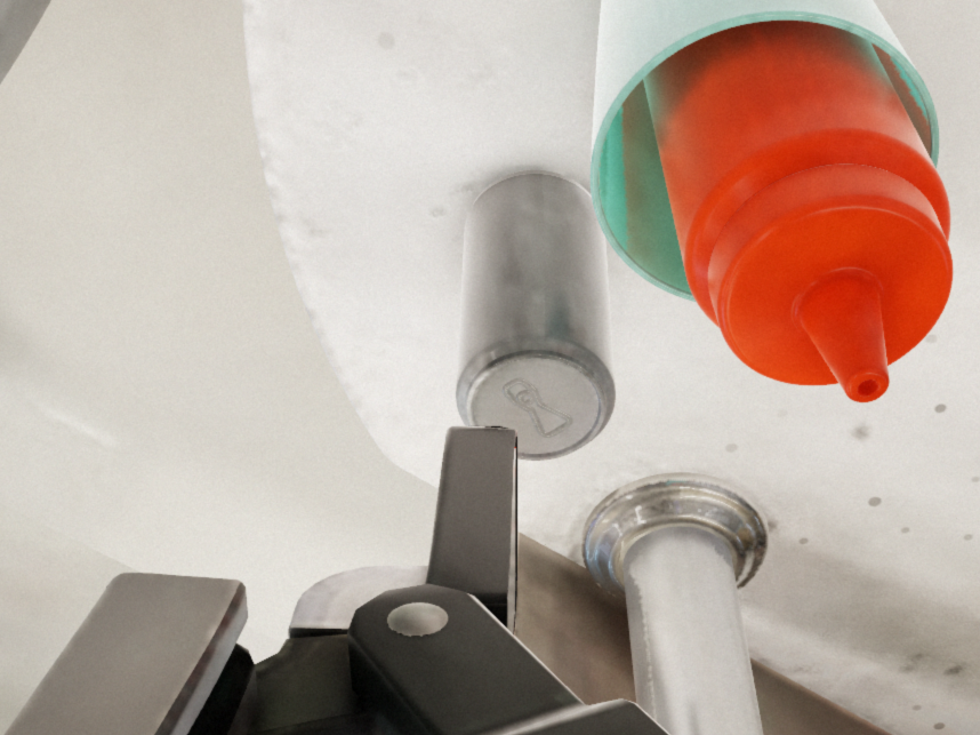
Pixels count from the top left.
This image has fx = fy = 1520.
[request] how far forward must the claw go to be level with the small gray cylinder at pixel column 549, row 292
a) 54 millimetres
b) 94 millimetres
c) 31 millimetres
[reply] b
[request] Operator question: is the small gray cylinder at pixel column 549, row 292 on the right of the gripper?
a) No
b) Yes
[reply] a
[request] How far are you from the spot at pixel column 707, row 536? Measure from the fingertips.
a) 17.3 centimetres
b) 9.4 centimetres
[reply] a
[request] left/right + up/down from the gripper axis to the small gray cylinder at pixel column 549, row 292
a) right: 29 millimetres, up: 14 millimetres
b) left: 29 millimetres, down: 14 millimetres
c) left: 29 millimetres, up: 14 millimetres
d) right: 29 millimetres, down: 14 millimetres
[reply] b
